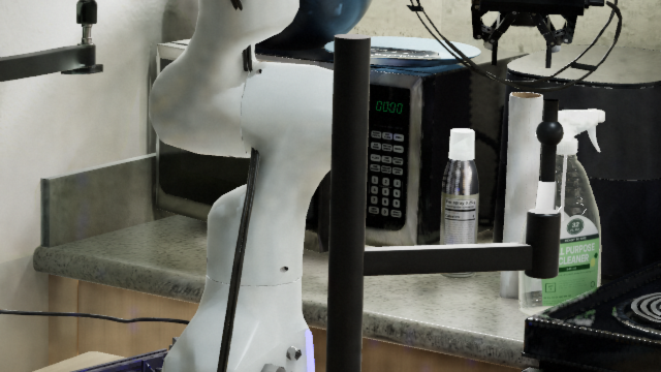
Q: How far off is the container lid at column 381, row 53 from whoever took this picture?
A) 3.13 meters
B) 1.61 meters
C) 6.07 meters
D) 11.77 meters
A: A) 3.13 meters
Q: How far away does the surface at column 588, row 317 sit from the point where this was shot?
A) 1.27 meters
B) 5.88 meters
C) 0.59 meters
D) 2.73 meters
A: D) 2.73 meters
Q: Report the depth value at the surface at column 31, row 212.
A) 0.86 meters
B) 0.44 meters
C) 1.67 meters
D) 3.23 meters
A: D) 3.23 meters
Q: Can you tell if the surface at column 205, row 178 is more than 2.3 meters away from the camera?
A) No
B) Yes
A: B) Yes
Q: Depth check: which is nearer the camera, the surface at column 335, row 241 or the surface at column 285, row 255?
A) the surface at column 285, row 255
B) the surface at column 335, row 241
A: B) the surface at column 335, row 241
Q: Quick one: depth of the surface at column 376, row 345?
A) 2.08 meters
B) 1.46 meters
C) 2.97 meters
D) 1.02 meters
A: C) 2.97 meters
